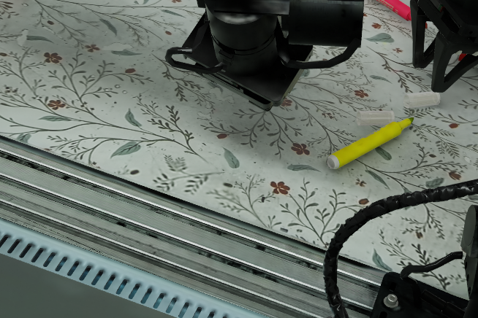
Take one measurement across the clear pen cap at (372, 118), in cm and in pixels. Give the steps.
True size ≈ 3.9 cm
Endpoints: (355, 118), (394, 118)
Size in the image = 394 - 355 = 39 px
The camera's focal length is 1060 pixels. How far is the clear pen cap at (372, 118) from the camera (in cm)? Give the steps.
Depth = focal length · true size / size in the image = 1060 · 3.9 / 39 = 106.0 cm
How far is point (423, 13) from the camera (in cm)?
107.6
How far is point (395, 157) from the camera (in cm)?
105.5
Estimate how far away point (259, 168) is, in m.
1.015
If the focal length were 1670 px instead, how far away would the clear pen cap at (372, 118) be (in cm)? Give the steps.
Depth = focal length · true size / size in the image = 1670 · 3.9 / 39 = 167.0 cm
